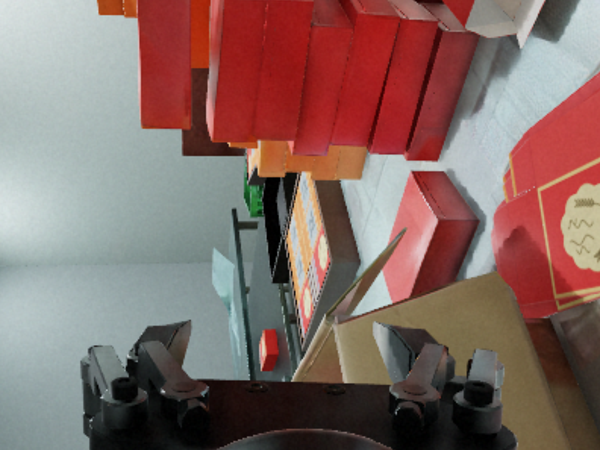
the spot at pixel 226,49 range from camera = 0.552 m
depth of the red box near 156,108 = 0.556 m
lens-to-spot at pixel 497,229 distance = 0.537 m
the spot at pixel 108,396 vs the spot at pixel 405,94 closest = the spot at pixel 108,396
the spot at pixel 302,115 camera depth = 0.618 m
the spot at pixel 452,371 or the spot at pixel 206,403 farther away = the spot at pixel 452,371
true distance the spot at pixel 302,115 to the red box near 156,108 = 0.162 m
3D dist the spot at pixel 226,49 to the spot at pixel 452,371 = 0.463 m
